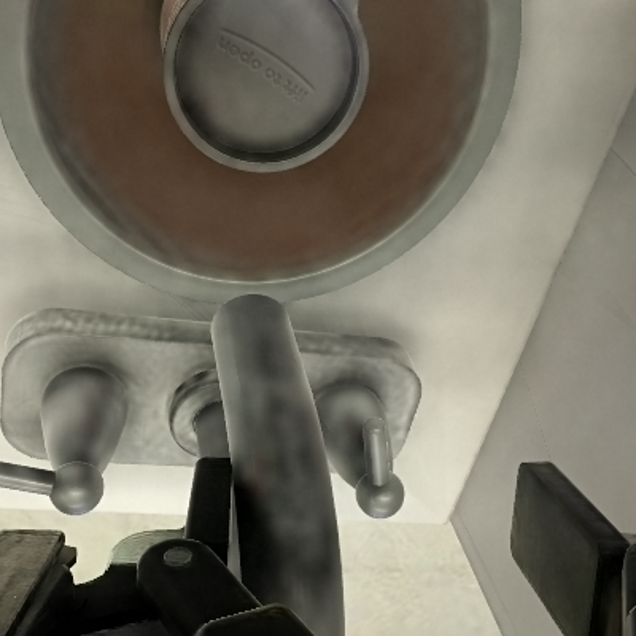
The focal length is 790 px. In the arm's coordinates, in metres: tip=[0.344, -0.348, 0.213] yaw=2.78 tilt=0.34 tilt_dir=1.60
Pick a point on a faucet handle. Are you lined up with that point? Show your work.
Faucet handle: pixel (94, 425)
Spot straight below the gripper: (258, 191)
Error right in the picture ≈ -0.064 m
Error up in the picture ≈ -0.048 m
Picture right, in the arm's axes = (cos(yaw), sin(yaw)) = (cos(2.78), sin(2.78)) = (-0.935, 0.354)
Picture up, in the arm's axes = (-sin(yaw), cos(yaw)) = (-0.354, -0.935)
Move = error right * picture right + error up * picture up = -0.064 * (-0.935, 0.354) + (-0.048) * (-0.354, -0.935) = (0.077, 0.022) m
Goal = tip + move = (0.344, -0.348) + (0.077, 0.022) = (0.421, -0.326) m
Length of the move = sqrt(0.077^2 + 0.022^2) = 0.080 m
Lined up (within 0.02 m)? 0.080 >= 0.02, so no
